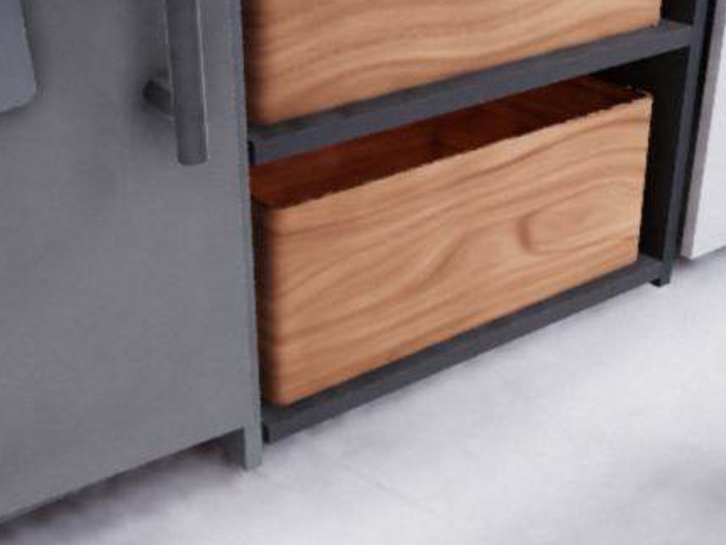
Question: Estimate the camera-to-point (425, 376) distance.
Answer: 27.4 inches

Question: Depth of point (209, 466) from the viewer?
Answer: 24.9 inches

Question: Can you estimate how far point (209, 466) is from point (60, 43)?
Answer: 10.2 inches

